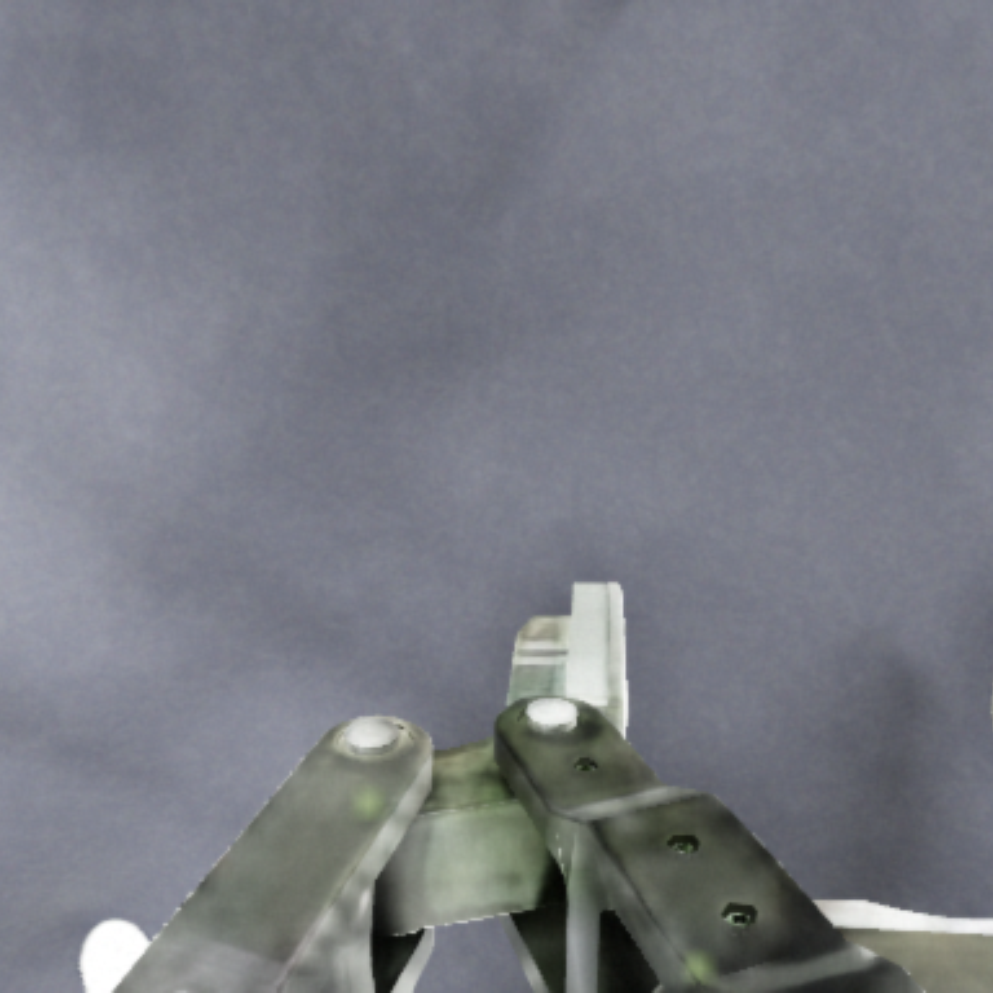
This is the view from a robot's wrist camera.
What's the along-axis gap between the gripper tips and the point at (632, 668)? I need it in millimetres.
28mm from the fingertips.
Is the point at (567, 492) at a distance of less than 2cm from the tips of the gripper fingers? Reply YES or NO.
NO
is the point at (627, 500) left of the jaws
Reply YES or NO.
YES
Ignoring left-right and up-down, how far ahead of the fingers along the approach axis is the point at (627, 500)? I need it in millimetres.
Around 30mm forward.
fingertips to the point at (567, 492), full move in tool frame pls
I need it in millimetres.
Move 35mm left, 12mm up and 31mm forward.
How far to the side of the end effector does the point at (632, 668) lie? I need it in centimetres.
2.4cm left, approximately.
